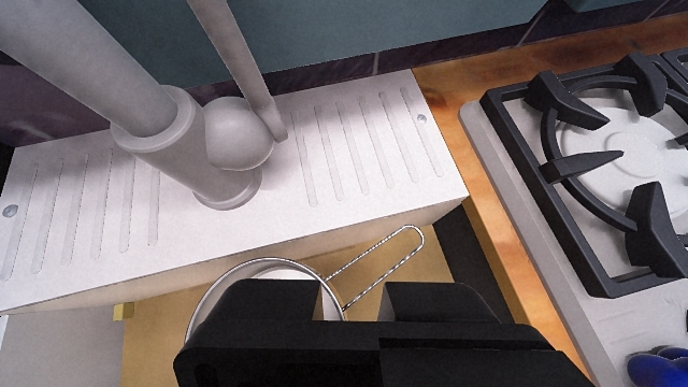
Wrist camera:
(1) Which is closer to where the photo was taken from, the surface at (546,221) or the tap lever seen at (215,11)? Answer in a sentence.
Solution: The surface at (546,221) and the tap lever seen at (215,11) differ in depth, and the closer of them is the tap lever seen at (215,11).
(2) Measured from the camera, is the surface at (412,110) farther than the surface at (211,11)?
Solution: yes
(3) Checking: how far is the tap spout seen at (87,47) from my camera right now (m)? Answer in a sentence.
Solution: The estimated depth of the tap spout seen at (87,47) from the camera is 0.067 m.
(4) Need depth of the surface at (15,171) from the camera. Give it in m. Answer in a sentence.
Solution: The distance from the camera to the surface at (15,171) is 0.174 m.
